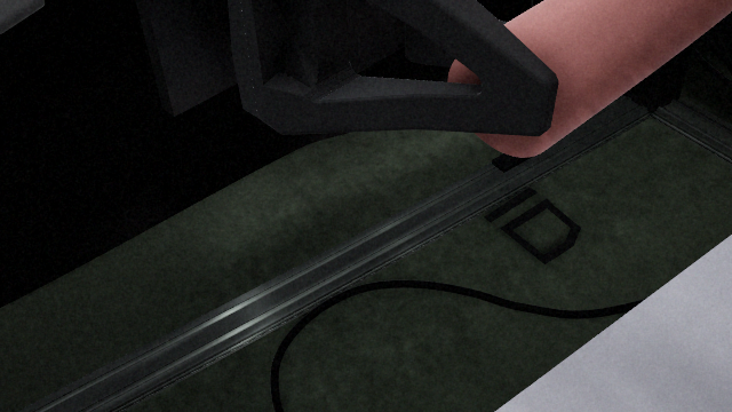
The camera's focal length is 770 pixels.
**Question:** Give me the depth of point 189,103.
**Answer:** About 8.5 inches

**Question:** Where along the depth axis is point 670,406, counting from the camera?
**Answer:** About 14.8 inches

**Question:** Depth check: is point 10,107 in front of point 206,301 from the camera's point of view?
**Answer:** Yep

**Question:** What's the distance from my viewpoint to point 190,4?
**Answer:** About 7.9 inches

**Question:** Is point 71,116 less than 90 inches out from the lens?
**Answer:** Yep

